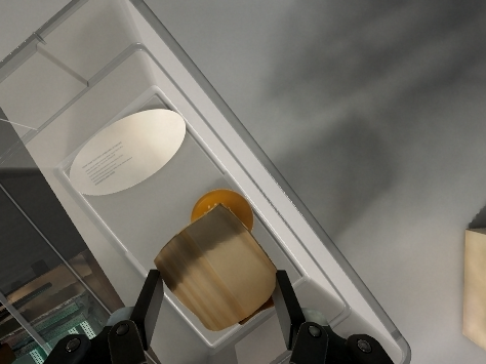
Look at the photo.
width of the toy food slice at (214,284)?
a: 12.5 centimetres
b: 25.5 centimetres
c: 51.9 centimetres
d: 6.1 centimetres
d: 6.1 centimetres
What gripper opening do I need for the white oval tag at (147,131)?
a: 11.1 centimetres
b: 4.5 centimetres
c: 7.1 centimetres
d: 17.5 centimetres
c: 7.1 centimetres
real length of the white oval tag at (147,131)?
a: 7.6 centimetres
b: 14.5 centimetres
b: 14.5 centimetres
How far back from the lens is the toy food slice at (214,284)?
a: 26.0 centimetres
b: 14.0 centimetres
b: 14.0 centimetres
depth of the white oval tag at (147,131)
a: 52.5 centimetres
b: 12.0 centimetres
c: 25.1 centimetres
d: 5.7 centimetres
c: 25.1 centimetres
